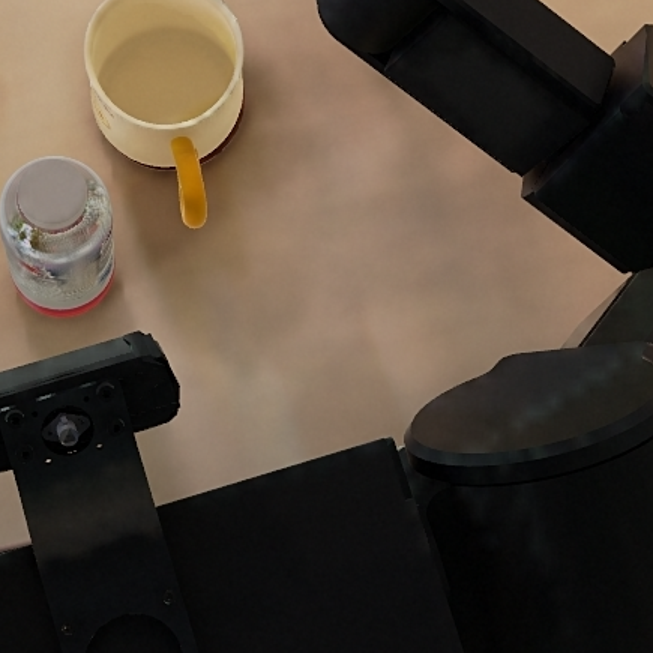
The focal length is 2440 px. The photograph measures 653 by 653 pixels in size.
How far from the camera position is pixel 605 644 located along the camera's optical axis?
1033 millimetres

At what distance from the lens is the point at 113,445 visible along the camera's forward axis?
3.204 ft

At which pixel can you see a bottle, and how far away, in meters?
(39, 246), 1.353 meters

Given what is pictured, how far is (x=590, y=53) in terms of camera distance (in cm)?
133.4

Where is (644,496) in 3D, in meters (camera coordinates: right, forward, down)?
(0.133, 1.025, 0.071)

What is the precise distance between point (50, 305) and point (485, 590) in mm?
502

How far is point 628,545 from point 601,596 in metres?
0.024

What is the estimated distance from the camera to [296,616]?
3.295ft

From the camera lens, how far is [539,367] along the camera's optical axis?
110.7cm

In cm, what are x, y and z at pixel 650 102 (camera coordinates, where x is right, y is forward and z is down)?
(17.4, 130.4, -12.0)

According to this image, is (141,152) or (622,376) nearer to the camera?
(622,376)

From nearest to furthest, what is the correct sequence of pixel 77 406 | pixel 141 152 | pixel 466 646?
pixel 77 406, pixel 466 646, pixel 141 152

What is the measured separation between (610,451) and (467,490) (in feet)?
0.204

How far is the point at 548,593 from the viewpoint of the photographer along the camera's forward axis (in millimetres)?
1028

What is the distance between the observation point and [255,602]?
39.54 inches

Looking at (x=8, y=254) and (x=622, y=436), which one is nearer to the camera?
(x=622, y=436)

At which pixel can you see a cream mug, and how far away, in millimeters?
[155,35], 1536 millimeters

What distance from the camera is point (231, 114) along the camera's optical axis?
149.9cm

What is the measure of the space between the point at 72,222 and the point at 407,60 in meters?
0.203
